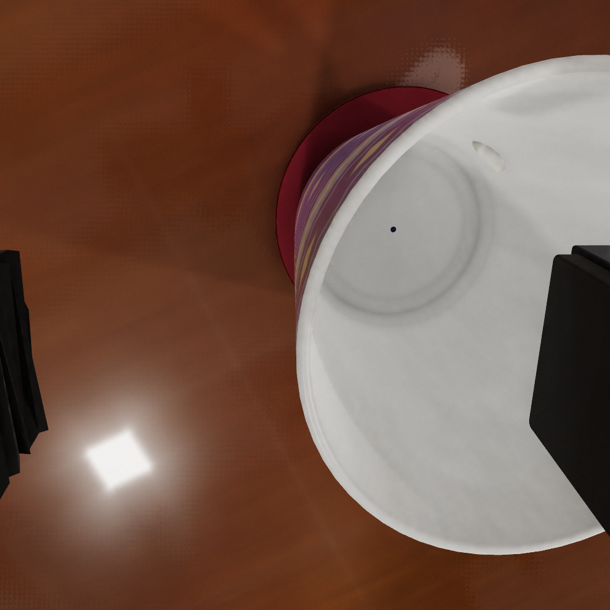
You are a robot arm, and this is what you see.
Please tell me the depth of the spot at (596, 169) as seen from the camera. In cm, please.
That's 13.8 cm.

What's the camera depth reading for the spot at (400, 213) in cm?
It's roughly 19.7 cm from the lens.

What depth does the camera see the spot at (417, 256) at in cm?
About 20.2 cm from the camera.

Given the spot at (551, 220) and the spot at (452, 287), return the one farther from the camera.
The spot at (452, 287), by depth.

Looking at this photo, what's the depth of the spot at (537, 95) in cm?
About 11.3 cm.

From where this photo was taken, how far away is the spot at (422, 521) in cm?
I'd say 11.7 cm.

